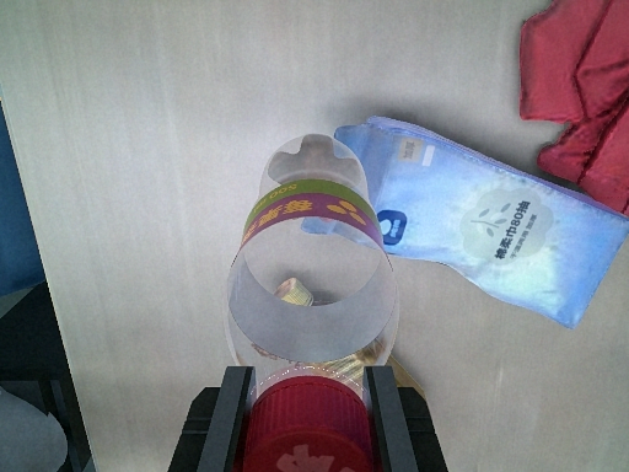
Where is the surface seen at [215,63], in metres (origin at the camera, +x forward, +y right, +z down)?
(0.412, -0.083, -0.145)

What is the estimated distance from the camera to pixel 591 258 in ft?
1.288

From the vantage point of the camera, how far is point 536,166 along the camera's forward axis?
0.445 m

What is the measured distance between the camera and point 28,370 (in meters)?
0.534

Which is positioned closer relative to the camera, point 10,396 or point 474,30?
point 474,30

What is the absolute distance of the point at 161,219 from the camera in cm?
46.7

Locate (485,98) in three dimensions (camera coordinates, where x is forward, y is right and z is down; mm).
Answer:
(423, 148, -118)

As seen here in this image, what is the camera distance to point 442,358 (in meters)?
0.527

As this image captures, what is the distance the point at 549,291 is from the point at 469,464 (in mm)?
292

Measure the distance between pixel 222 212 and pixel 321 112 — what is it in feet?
0.429

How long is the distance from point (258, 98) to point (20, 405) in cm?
41.3

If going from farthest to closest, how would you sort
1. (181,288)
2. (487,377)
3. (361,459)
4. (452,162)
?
(487,377), (181,288), (452,162), (361,459)

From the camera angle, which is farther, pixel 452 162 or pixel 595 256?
pixel 595 256

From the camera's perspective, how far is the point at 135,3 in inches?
15.54

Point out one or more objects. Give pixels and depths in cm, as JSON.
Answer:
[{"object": "clear drink bottle", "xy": [305, 291], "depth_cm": 13.7}, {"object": "blue tissue pack", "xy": [484, 237], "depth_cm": 38.8}]

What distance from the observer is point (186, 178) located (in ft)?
1.480

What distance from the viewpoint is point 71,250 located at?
47.9 centimetres

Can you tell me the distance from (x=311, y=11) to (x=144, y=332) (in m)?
0.354
